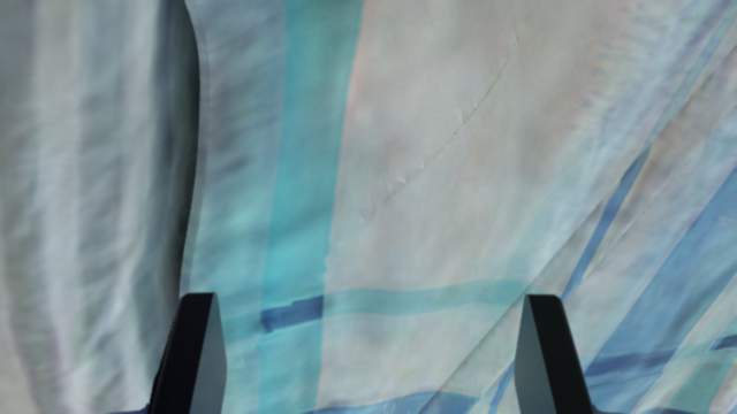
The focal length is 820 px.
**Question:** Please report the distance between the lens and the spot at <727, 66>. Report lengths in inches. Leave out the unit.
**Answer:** 11.5

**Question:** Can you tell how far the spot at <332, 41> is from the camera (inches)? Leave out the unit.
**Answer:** 8.1

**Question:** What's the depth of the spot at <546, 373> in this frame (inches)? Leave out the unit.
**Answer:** 5.2

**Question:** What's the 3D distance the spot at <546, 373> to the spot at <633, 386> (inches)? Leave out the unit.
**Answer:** 14.2

